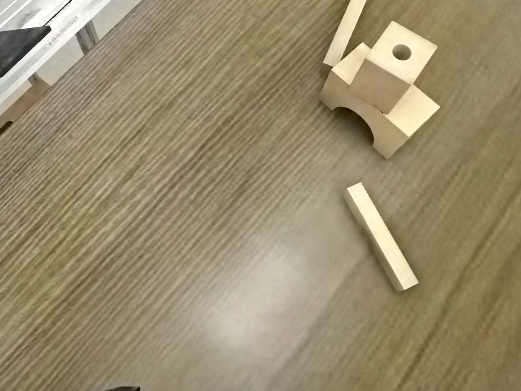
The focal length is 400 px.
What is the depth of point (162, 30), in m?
0.29
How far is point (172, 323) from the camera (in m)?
0.24
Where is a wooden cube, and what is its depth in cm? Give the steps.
Position in the image: (382, 88)
Edges: (369, 53), (413, 82)
Size in the image = sqrt((413 - 369)^2 + (82 - 53)^2) = 53 px
Physical size: about 2.8 cm
Depth = focal length * physical size / size in the image = 400 * 2.8 / 53 = 21.1 cm
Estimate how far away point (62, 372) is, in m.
0.23
